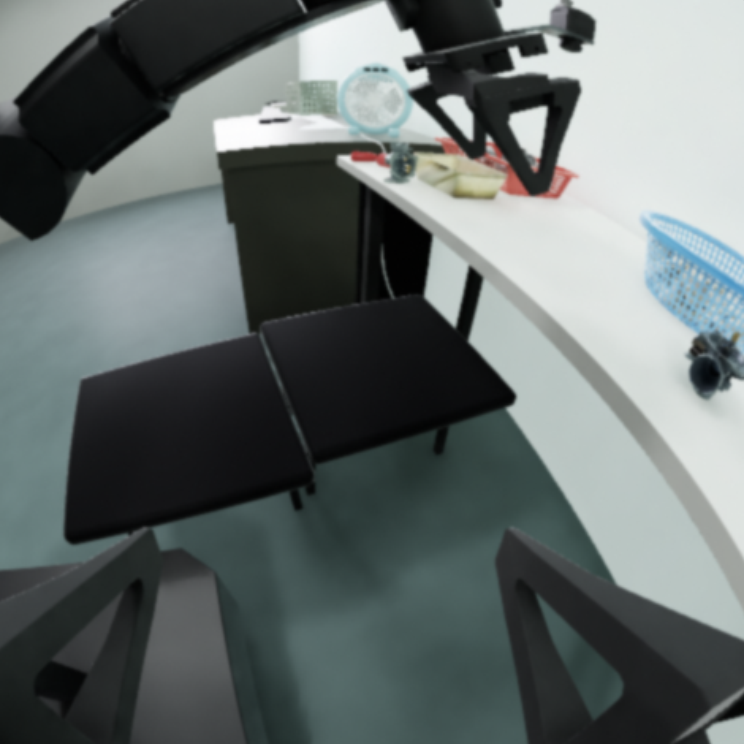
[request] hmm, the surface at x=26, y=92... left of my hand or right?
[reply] Hmm, left.
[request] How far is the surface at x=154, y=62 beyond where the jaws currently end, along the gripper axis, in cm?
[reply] Roughly 15.4 cm.
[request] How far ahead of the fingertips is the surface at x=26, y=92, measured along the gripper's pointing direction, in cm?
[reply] The surface at x=26, y=92: 14.0 cm.
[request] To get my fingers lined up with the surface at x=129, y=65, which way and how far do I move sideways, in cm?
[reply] Approximately 11.9 cm to the left.
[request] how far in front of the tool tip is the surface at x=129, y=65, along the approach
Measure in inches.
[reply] Approx. 6.0 in.
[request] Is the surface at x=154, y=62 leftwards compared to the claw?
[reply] yes
